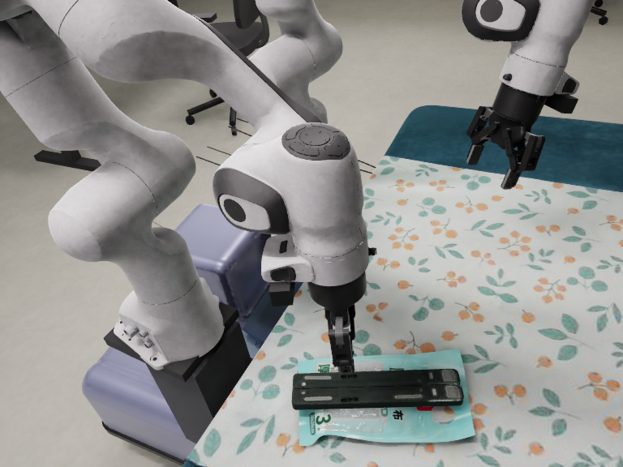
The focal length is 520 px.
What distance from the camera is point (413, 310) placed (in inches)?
39.40

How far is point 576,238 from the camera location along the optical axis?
43.05 inches

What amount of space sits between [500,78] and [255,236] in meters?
0.622

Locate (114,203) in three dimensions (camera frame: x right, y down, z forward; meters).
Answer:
(-0.271, -0.041, 0.720)

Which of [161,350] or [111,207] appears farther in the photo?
[161,350]

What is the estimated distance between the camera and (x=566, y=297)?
3.216ft

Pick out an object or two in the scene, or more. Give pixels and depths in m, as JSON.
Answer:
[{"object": "black folded stand", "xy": [402, 382], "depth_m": 0.848}]

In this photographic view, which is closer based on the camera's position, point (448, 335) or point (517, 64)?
point (517, 64)

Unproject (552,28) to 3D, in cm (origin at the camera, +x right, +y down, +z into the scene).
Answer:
(34.9, -29.7, 75.8)

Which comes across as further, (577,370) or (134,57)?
(577,370)

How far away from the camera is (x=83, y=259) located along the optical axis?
2.392 ft

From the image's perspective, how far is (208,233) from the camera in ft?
3.969

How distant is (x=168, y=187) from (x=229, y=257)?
37.3 centimetres

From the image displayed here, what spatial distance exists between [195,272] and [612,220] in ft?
2.885

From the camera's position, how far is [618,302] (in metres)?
0.957

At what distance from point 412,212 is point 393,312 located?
0.311m

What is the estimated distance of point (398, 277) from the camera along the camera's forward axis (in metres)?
1.070

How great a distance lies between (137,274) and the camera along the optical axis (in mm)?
828
